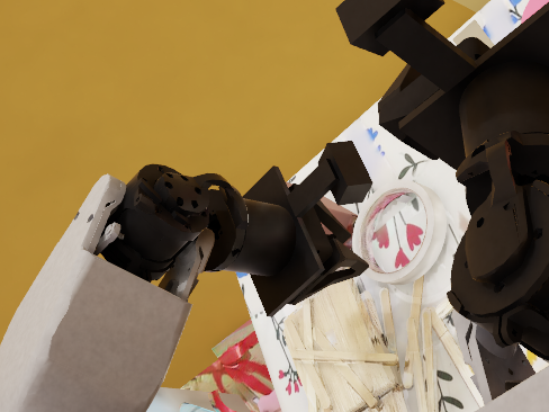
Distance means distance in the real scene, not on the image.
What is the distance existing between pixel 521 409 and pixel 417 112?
18.7 cm

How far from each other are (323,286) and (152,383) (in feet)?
0.676

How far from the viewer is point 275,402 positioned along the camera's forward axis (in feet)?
4.634

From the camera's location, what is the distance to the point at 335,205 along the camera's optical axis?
3.758 feet

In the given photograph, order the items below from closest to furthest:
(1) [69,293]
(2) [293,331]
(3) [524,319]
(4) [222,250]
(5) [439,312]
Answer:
(3) [524,319] → (1) [69,293] → (4) [222,250] → (5) [439,312] → (2) [293,331]

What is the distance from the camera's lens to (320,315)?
1.119 m

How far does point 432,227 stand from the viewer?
104.9 centimetres

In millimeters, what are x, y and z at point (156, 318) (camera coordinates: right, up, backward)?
(-80, -77, -830)

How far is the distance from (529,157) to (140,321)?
0.371 meters

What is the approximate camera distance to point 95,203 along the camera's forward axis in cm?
83.8

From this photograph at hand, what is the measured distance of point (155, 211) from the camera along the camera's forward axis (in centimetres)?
83.3

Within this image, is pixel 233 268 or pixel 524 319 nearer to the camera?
pixel 524 319

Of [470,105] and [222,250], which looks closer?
[470,105]

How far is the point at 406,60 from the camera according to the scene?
0.559 metres

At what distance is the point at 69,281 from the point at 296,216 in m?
0.191

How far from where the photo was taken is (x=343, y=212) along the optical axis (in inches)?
44.10

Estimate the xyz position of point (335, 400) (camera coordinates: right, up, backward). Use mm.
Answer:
(56, -177, -1084)
